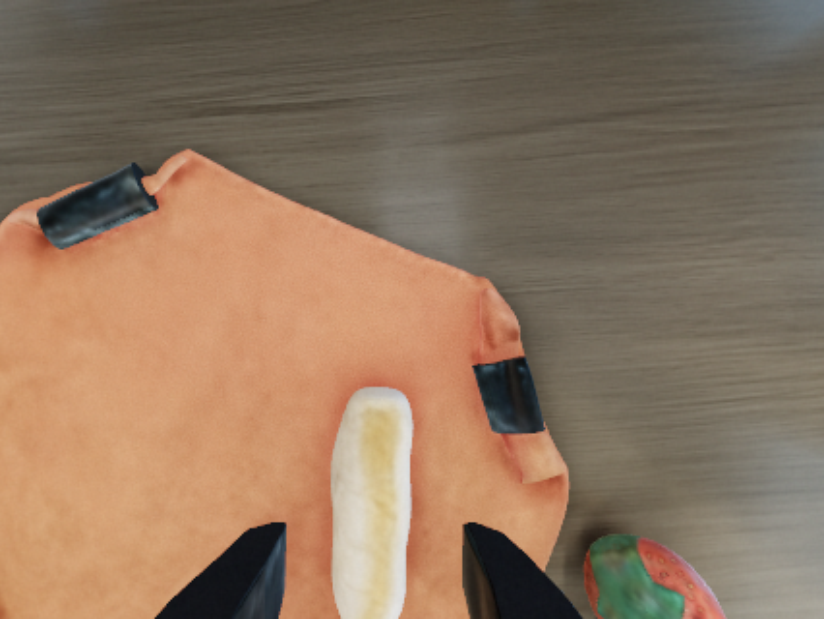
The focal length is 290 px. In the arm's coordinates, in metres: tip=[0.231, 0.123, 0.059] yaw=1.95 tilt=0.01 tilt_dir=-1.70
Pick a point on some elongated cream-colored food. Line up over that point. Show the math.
Elongated cream-colored food: pixel (372, 538)
Going straight down, the gripper lands at: (376, 510)
Gap right in the image ≈ -0.002 m
Gap up in the image ≈ -0.011 m
Image right, in the arm's axes = (cos(yaw), sin(yaw)) = (cos(1.95), sin(1.95)) = (-0.370, 0.929)
Image up, in the arm's axes = (-sin(yaw), cos(yaw)) = (-0.929, -0.370)
Move = gap right * image right + gap up * image up = -0.002 * (-0.370, 0.929) + (-0.011) * (-0.929, -0.370) = (0.011, 0.002) m
Target = tip + move = (0.231, 0.123) + (0.011, 0.002) = (0.242, 0.125) m
Length of the move = sqrt(0.011^2 + 0.002^2) = 0.011 m
Lined up to begin with (within 0.02 m)? 0.011 < 0.02, so yes
